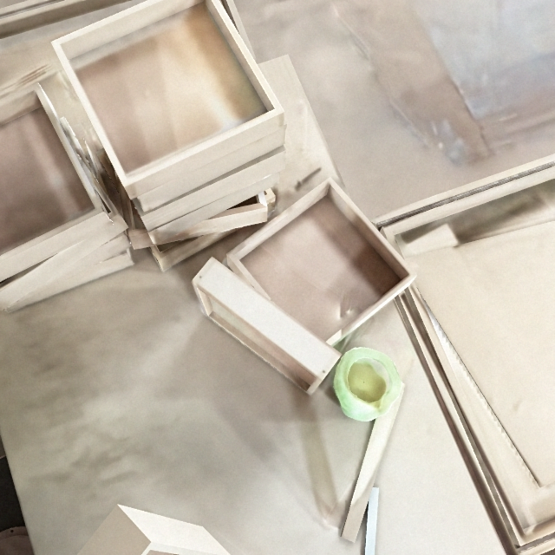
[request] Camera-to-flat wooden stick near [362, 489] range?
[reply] 96.6 cm.
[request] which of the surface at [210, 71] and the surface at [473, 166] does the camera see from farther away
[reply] The surface at [473, 166].
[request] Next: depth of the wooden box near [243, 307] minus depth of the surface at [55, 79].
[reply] -37.0 cm.
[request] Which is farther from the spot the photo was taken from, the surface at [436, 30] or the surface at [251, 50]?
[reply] The surface at [436, 30].
